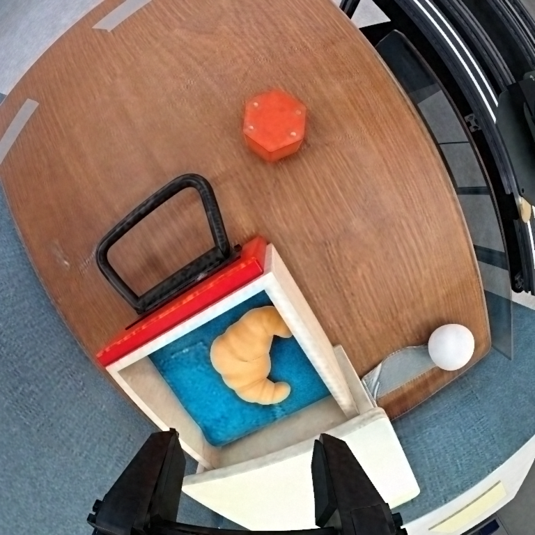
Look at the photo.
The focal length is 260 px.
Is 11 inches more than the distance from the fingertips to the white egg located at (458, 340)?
yes
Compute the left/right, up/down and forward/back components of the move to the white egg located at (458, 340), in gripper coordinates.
right 7.0 inches; down 0.6 inches; forward 3.8 inches
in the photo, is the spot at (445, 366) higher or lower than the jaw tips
higher
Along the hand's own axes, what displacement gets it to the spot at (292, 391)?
right 1.0 inches; down 1.1 inches; forward 2.8 inches
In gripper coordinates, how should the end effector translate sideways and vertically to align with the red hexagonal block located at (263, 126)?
right 0.2 inches; up 5.6 inches
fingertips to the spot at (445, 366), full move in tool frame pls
right 6.8 inches; down 1.7 inches; forward 3.9 inches
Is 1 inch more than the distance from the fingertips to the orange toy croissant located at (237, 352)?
no
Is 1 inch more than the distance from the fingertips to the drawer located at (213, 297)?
no
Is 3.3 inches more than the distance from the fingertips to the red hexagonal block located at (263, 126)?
no
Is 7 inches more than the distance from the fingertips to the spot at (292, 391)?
yes
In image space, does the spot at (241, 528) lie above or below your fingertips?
below
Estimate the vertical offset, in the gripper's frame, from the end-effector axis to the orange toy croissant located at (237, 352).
up 0.4 inches
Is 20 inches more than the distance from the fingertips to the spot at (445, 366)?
yes
